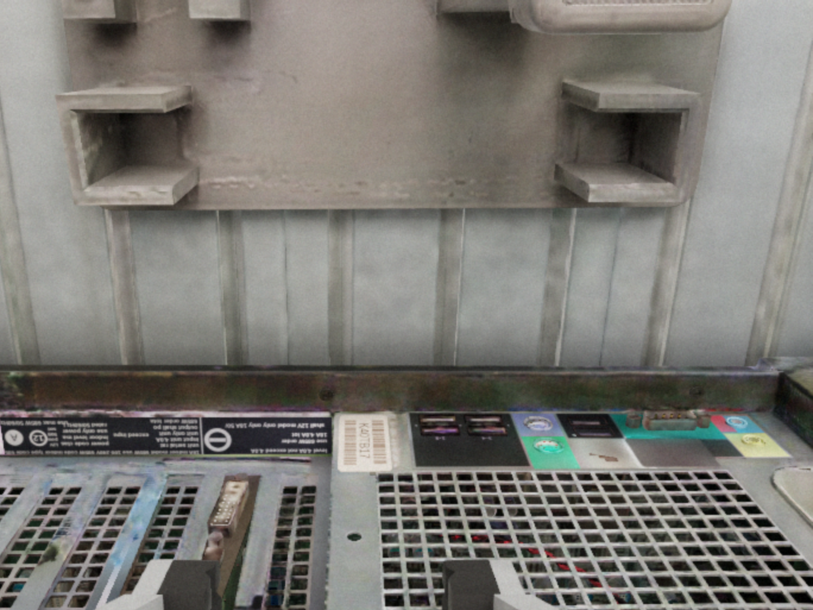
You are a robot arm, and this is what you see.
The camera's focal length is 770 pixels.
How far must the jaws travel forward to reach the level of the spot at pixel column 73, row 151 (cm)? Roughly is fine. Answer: Approximately 7 centimeters.
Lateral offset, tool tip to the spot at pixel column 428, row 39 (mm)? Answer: Right: 28 millimeters.
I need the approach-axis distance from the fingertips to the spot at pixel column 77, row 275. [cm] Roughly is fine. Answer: Approximately 12 centimeters.
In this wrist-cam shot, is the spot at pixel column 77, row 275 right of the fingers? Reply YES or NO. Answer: NO.
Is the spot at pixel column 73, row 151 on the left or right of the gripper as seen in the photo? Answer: Left.
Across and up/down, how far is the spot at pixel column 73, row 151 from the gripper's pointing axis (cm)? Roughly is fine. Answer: Left: 7 centimeters; up: 10 centimeters.
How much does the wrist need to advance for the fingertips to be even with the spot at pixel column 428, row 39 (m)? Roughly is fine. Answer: Approximately 0.10 meters.
